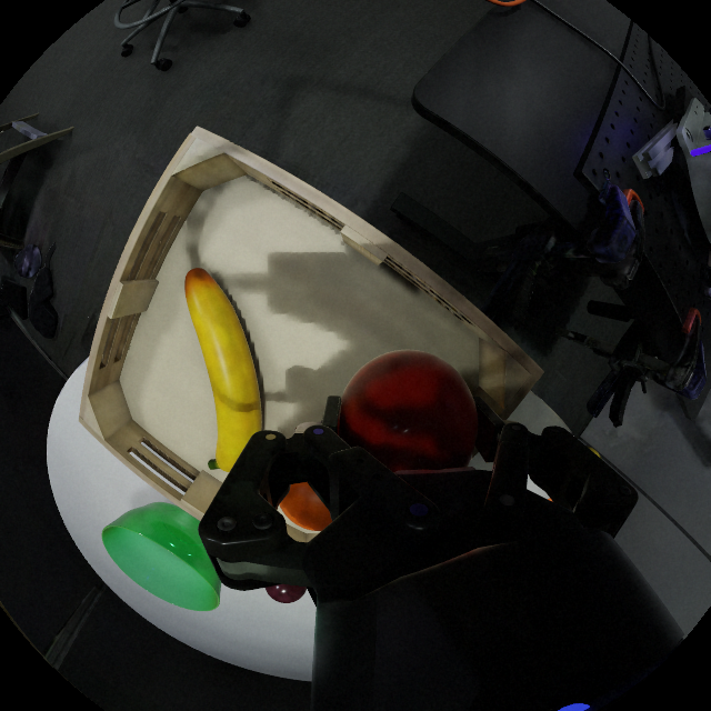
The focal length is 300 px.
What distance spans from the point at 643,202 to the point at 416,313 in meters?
0.27

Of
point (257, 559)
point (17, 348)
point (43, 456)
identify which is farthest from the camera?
point (17, 348)

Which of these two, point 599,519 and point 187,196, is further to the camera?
point 187,196

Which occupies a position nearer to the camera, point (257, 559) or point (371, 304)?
point (257, 559)

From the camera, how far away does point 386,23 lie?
2.157 ft

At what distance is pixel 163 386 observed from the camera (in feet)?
0.79

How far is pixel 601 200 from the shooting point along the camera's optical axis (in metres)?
0.16

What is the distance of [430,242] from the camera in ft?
2.97

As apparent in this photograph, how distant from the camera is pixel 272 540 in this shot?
6.4cm

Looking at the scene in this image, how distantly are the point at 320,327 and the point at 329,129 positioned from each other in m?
0.94

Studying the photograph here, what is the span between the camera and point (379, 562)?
59 mm

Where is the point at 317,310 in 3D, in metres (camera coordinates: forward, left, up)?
(0.224, 0.029, 0.034)

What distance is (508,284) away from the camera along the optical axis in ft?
0.93

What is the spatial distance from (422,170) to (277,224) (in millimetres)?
863

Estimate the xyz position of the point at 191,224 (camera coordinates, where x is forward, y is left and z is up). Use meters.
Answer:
(0.205, 0.135, 0.107)

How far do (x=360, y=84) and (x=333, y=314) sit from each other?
1066mm

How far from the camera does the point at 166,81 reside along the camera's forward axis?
703 mm

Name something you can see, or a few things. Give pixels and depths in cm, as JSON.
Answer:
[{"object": "yellow banana", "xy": [232, 366], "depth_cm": 19.7}]
